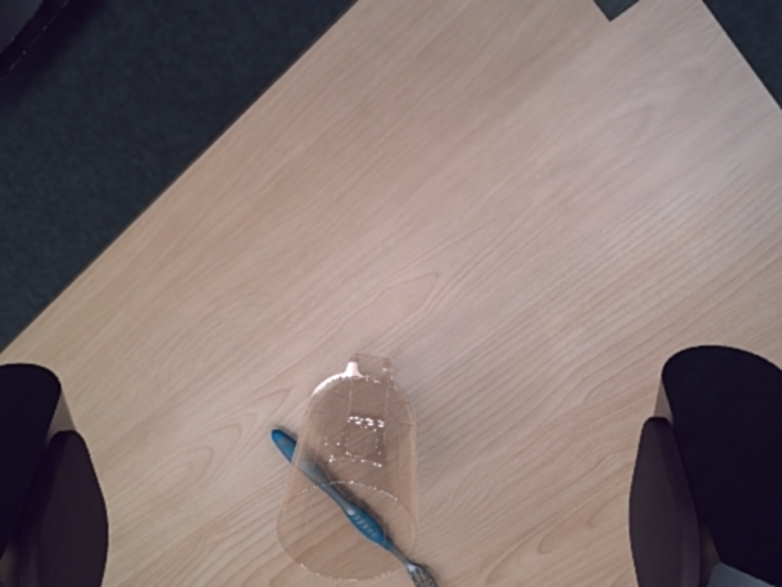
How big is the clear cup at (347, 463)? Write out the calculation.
Real span ~ 12.4 cm
Edge pixels: (347, 363), (347, 580)
Span in pixels = 580 - 363 = 217 px
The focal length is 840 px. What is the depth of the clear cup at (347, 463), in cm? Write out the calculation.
Distance = focal length * real span / span in pixels = 840 * 12.4 / 217 = 48.0 cm
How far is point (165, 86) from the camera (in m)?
1.09
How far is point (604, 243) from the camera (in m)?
0.47
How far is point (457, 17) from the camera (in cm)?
40.6
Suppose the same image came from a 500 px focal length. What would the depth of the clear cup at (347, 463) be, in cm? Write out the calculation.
Distance = focal length * real span / span in pixels = 500 * 12.4 / 217 = 28.6 cm
